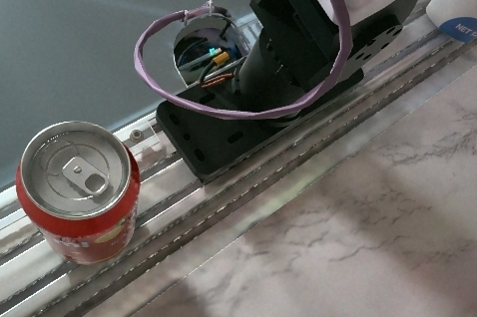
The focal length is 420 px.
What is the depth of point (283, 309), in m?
0.34
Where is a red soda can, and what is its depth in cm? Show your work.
Location: (94, 216)
Edges: (35, 226), (132, 153)
Size in pixels = sqrt((132 - 35)^2 + (226 - 153)^2) = 121 px
Real size ≈ 6.4 cm
Depth = focal length * real size / size in pixels = 420 * 6.4 / 121 = 22.2 cm
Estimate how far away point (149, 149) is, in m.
0.36
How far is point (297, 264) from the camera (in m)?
0.35
